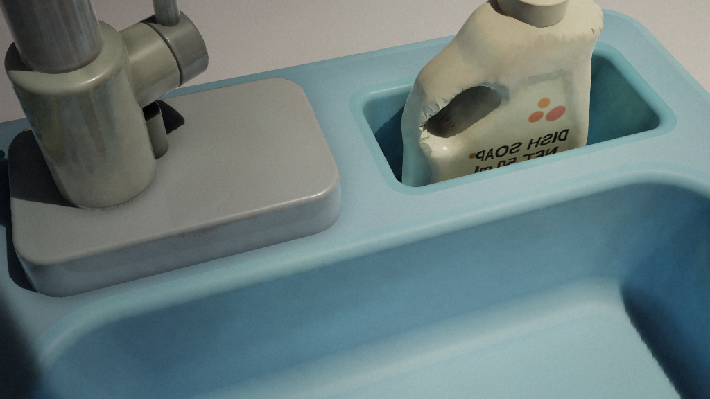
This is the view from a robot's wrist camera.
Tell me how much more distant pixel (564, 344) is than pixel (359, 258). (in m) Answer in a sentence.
The extra depth of pixel (564, 344) over pixel (359, 258) is 0.048m.
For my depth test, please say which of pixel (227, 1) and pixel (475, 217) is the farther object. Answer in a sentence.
In terms of distance to the camera, between pixel (227, 1) and pixel (475, 217) the larger belongs to pixel (227, 1).
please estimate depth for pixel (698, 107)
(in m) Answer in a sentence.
The camera depth at pixel (698, 107) is 0.236m.
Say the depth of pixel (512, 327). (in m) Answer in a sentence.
From where the picture was taken, pixel (512, 327) is about 0.248m away.
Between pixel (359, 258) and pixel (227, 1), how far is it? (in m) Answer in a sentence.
A string stretched from pixel (227, 1) to pixel (359, 258) would measure 0.274m.
